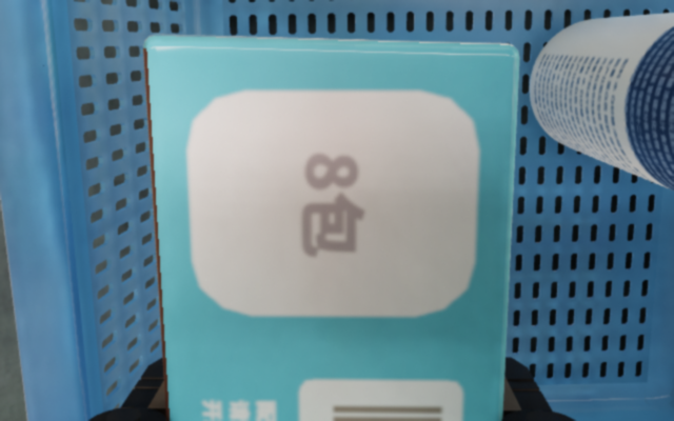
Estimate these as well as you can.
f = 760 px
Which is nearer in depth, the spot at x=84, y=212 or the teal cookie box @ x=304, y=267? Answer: Pretty sure it's the teal cookie box @ x=304, y=267.
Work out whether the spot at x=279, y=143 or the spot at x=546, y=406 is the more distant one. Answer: The spot at x=546, y=406 sits farther back.
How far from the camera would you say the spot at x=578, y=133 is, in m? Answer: Its depth is about 0.245 metres.
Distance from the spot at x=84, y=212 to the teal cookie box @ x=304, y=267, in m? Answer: About 0.121 metres apart.
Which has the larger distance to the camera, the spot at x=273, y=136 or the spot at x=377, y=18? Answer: The spot at x=377, y=18 is farther.
